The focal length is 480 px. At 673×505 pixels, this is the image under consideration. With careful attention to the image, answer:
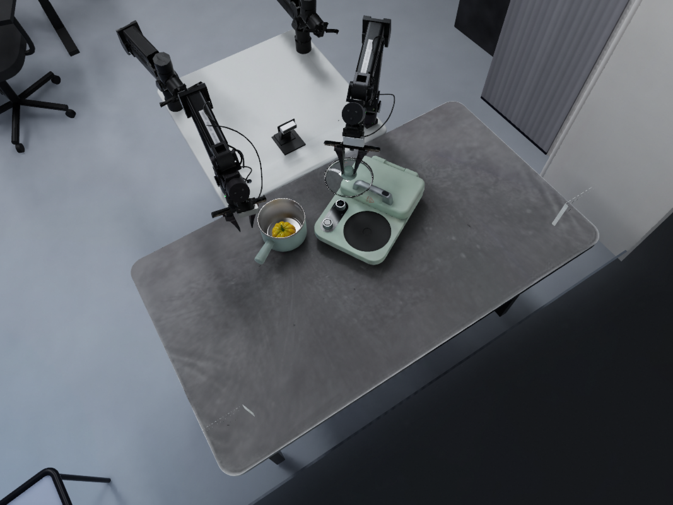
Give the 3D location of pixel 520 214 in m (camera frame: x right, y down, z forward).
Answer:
(0.626, -0.128, 1.667)

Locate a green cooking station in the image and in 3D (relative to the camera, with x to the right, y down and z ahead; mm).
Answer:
[350, 233], at (45, -61, 1587)

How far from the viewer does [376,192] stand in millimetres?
1574

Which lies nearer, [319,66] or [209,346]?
[209,346]

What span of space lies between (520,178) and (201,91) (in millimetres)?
1125

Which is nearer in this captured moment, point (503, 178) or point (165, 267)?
point (165, 267)

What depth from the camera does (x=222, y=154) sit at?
1327mm

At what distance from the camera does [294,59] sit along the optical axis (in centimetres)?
204.9

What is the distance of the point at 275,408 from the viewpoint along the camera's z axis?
4.492 ft

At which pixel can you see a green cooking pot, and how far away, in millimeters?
(287, 212), 1673 millimeters

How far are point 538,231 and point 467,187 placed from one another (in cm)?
28.1

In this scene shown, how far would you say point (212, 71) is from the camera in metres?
2.02

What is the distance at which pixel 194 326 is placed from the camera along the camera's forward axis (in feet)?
4.90

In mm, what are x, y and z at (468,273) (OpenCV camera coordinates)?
(423, 66, 1564)

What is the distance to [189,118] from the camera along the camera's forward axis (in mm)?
1903

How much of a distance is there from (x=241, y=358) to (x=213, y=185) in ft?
2.20

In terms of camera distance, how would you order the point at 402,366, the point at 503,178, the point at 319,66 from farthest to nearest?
the point at 319,66 → the point at 503,178 → the point at 402,366

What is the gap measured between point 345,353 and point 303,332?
0.484 feet

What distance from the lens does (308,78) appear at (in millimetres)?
1997
